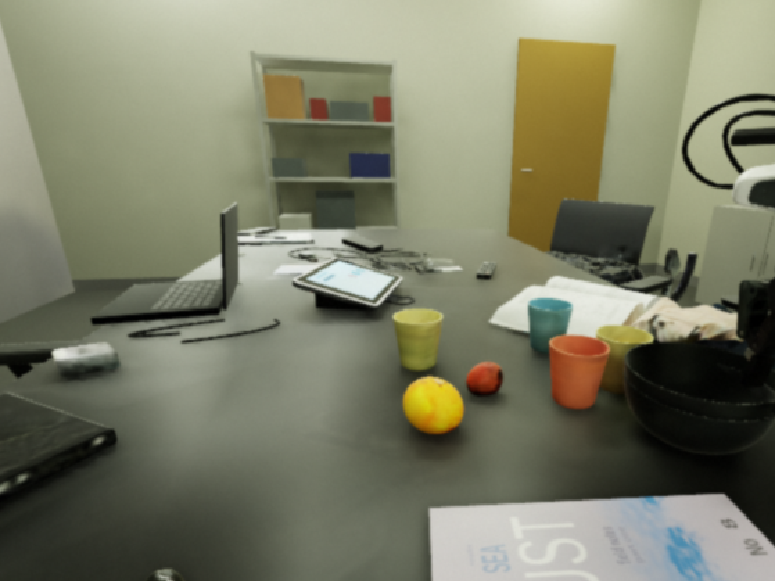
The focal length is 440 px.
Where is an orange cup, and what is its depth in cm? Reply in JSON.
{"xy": [567, 375], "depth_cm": 56.8}
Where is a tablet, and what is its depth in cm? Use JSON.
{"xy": [334, 280], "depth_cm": 99.5}
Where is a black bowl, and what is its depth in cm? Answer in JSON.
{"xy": [717, 397], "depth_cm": 56.5}
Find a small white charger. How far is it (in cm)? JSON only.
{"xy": [76, 355], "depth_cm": 66.2}
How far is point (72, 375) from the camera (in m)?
0.663
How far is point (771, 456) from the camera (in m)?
0.498
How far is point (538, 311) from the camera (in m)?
0.738
